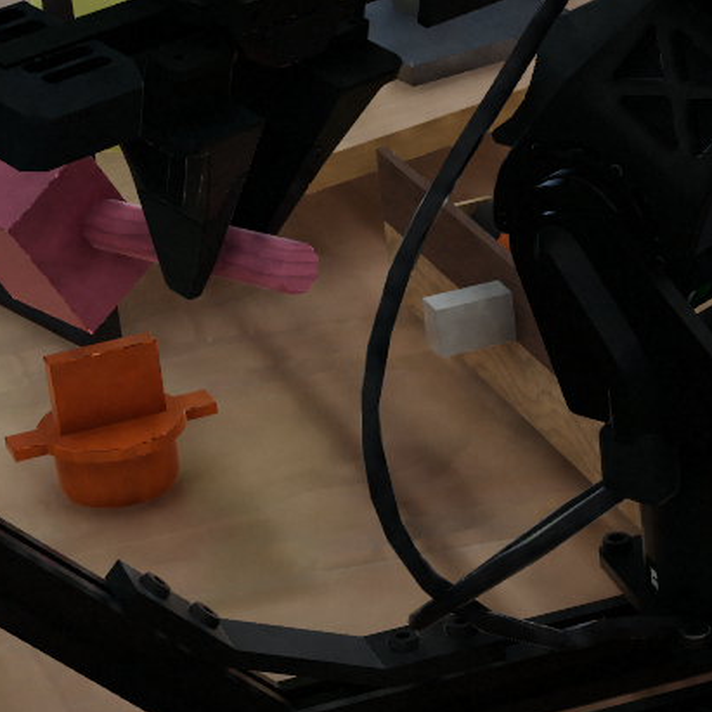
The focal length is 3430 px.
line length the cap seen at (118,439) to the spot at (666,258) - 10.7 inches
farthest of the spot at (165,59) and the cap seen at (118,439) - The cap seen at (118,439)
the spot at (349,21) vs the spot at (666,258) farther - The spot at (349,21)
